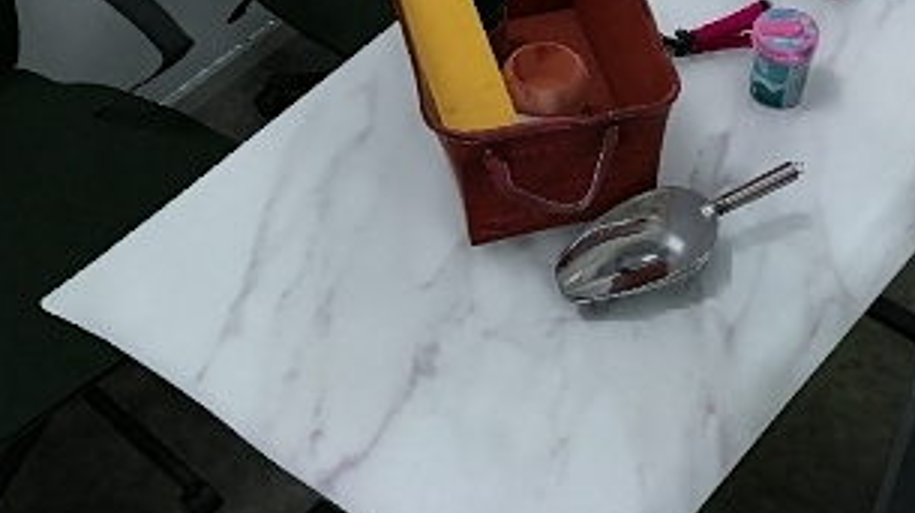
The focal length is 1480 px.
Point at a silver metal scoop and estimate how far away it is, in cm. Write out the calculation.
Position in the image: (670, 229)
Edges: (555, 278), (794, 182)
Apparent size = √((794 - 555)² + (278 - 182)²) = 258 px
Physical size ≈ 25.9 cm
Distance from the camera = focal length × physical size / apparent size = 1480 × 25.9 / 258 = 148.6 cm
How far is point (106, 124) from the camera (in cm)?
201.2
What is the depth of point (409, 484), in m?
1.32
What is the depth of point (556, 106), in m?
1.52
